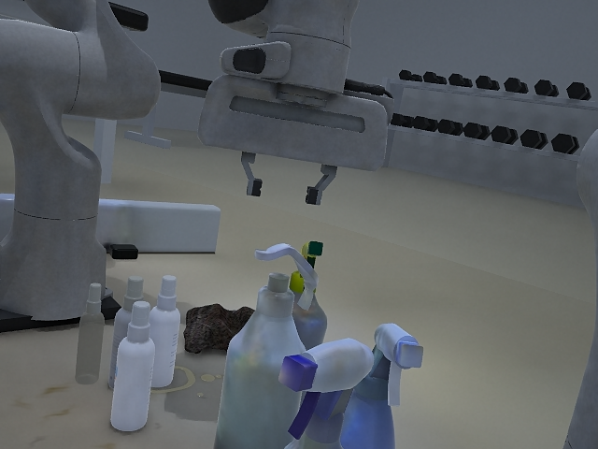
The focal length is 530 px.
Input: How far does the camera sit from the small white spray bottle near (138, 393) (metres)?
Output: 0.542 metres
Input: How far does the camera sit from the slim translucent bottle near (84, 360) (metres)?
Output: 0.611 metres
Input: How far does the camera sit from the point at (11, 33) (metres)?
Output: 0.642 metres
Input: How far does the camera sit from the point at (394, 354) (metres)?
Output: 0.415 metres
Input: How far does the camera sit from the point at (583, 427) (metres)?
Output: 0.356 metres
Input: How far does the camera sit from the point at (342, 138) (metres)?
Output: 0.559 metres
